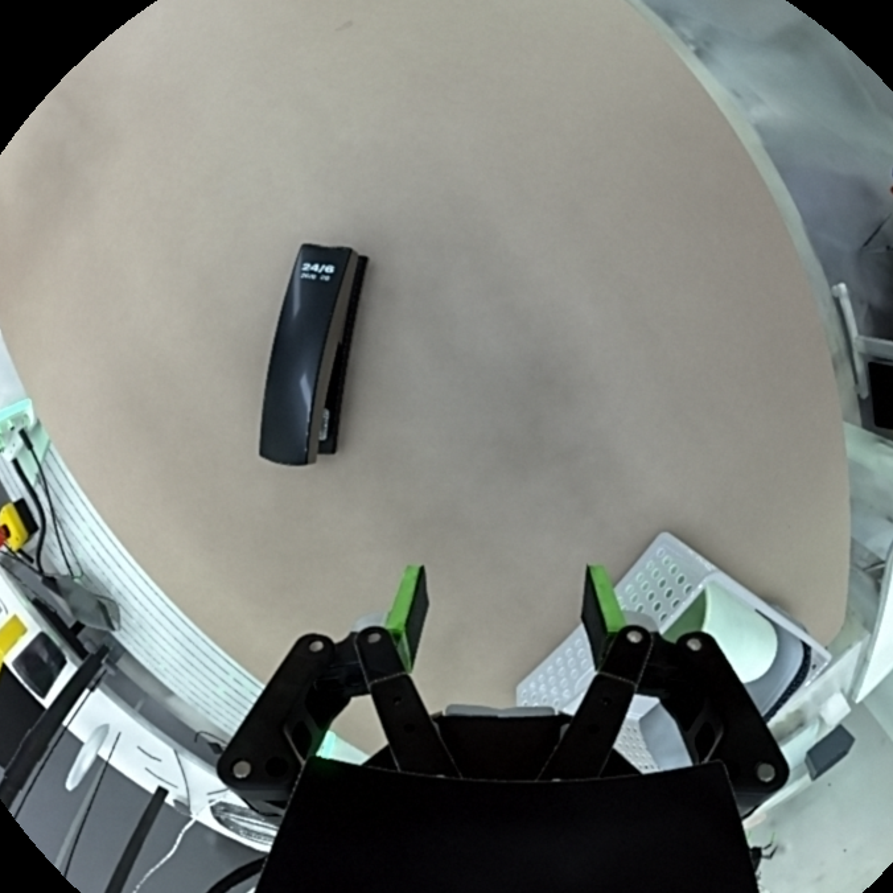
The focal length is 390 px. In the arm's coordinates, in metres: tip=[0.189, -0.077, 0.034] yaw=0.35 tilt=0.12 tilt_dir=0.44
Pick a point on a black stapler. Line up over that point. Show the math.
Black stapler: at (315, 307)
Where the gripper would land: (486, 488)
Gap right in the picture ~ -0.081 m
Gap up in the picture ~ 0.117 m
Picture right, in the arm's axes = (cos(yaw), sin(yaw)) = (cos(0.35), sin(0.35)) = (0.939, 0.343)
Picture up, in the arm's axes = (-sin(yaw), cos(yaw)) = (-0.343, 0.939)
Move = gap right * picture right + gap up * picture up = -0.081 * (0.939, 0.343) + 0.117 * (-0.343, 0.939) = (-0.116, 0.082) m
Target = tip + move = (0.189, -0.077) + (-0.116, 0.082) = (0.073, 0.005) m
Distance to move = sqrt((-0.116)**2 + 0.082**2) = 0.142 m
Already lined up (within 0.02 m)? 0.142 >= 0.02, so no
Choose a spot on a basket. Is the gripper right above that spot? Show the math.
Basket: at (690, 564)
Where the gripper would land: (486, 488)
Gap right in the picture ~ 0.126 m
Gap up in the picture ~ -0.040 m
Picture right, in the arm's axes = (cos(yaw), sin(yaw)) = (cos(0.35), sin(0.35)) = (0.939, 0.343)
Picture up, in the arm's axes = (-sin(yaw), cos(yaw)) = (-0.343, 0.939)
Move = gap right * picture right + gap up * picture up = 0.126 * (0.939, 0.343) + (-0.040) * (-0.343, 0.939) = (0.132, 0.006) m
Target = tip + move = (0.189, -0.077) + (0.132, 0.006) = (0.321, -0.071) m
Distance to move = sqrt(0.132**2 + 0.006**2) = 0.132 m
Lined up (within 0.02 m)? 0.132 >= 0.02, so no
